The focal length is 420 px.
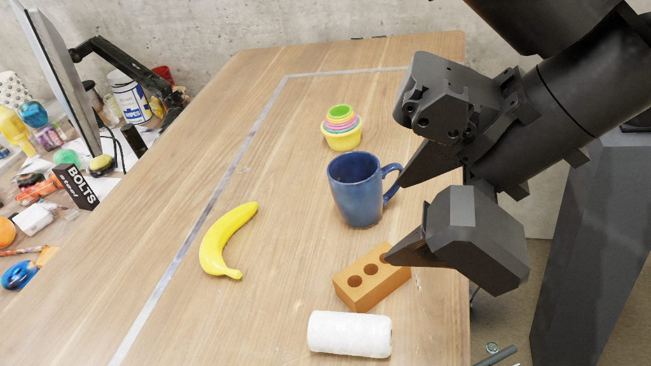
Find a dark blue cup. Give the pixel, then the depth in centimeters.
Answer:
(358, 166), 68.6 centimeters

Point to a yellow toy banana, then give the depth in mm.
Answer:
[236, 219], 719 mm

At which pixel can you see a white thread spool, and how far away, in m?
[360, 336], 0.488 m

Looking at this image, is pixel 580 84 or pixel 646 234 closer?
pixel 580 84

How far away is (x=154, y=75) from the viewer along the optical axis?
4.033 feet

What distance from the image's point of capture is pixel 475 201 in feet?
0.765

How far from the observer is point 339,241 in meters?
0.670

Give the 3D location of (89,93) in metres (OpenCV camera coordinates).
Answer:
(-0.815, -0.308, 1.435)

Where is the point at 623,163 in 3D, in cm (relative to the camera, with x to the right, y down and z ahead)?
(53.1, -3.4, 73.9)

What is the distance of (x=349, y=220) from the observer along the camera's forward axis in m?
0.665

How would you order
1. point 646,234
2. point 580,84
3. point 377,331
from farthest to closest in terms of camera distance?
point 646,234 → point 377,331 → point 580,84

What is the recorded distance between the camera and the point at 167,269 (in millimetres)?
692

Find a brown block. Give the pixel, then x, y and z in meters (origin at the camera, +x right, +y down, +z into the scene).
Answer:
(372, 274), at (0.067, 0.130, 0.591)

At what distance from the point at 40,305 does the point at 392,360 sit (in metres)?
0.579

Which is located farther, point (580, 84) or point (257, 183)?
point (257, 183)

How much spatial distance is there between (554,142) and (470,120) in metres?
0.050

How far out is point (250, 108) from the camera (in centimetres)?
107.3

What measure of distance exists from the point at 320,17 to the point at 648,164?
939mm

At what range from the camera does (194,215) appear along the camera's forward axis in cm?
78.8

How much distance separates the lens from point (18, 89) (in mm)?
1635

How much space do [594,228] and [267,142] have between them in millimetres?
710
